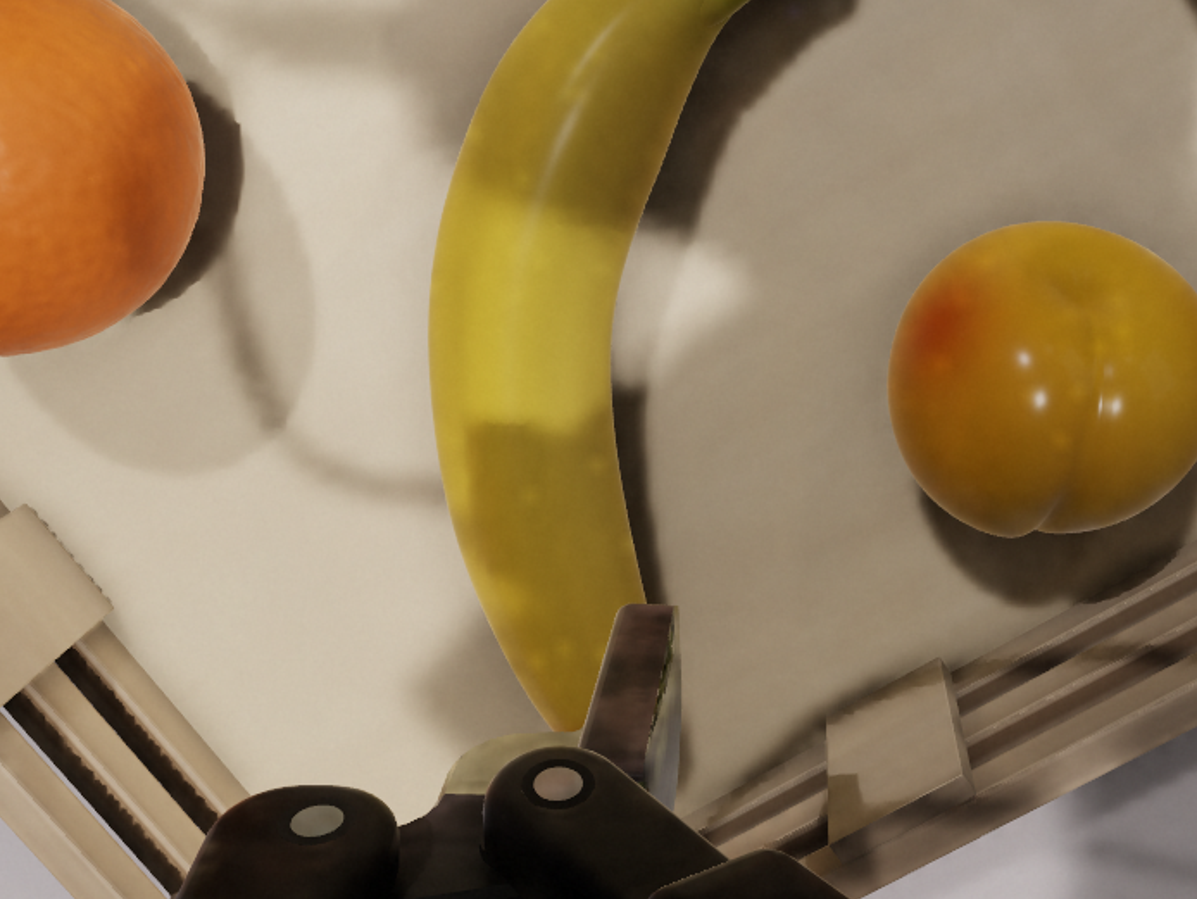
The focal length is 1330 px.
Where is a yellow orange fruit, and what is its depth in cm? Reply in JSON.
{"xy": [1049, 364], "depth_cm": 22.1}
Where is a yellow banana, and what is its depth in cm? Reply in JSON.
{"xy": [580, 97], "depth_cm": 23.1}
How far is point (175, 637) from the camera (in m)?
0.305
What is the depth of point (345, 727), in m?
0.311
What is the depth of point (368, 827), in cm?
10.4
